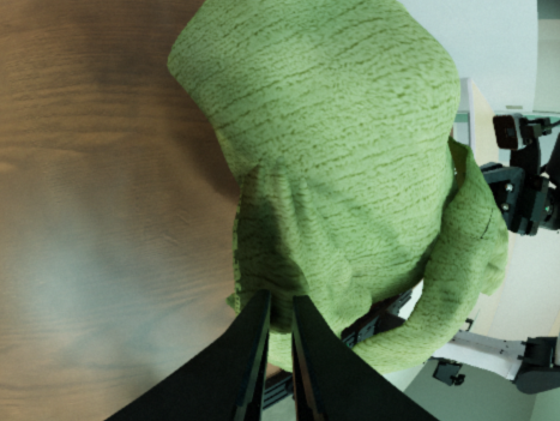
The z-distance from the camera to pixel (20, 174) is six inches.
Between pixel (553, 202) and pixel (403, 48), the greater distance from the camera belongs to pixel (553, 202).
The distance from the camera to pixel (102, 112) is eight inches.
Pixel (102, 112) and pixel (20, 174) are four inches apart.
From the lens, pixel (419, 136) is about three inches away.
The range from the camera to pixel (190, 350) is eleven inches.
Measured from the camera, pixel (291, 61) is three inches away.
